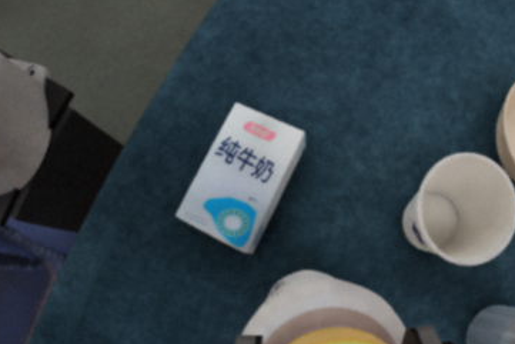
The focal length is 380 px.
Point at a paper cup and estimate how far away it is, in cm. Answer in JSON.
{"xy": [470, 206], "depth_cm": 28.7}
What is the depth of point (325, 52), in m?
0.38
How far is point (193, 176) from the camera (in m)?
0.34
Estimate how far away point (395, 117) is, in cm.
34.8
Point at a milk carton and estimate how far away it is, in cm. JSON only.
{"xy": [223, 201], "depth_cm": 28.7}
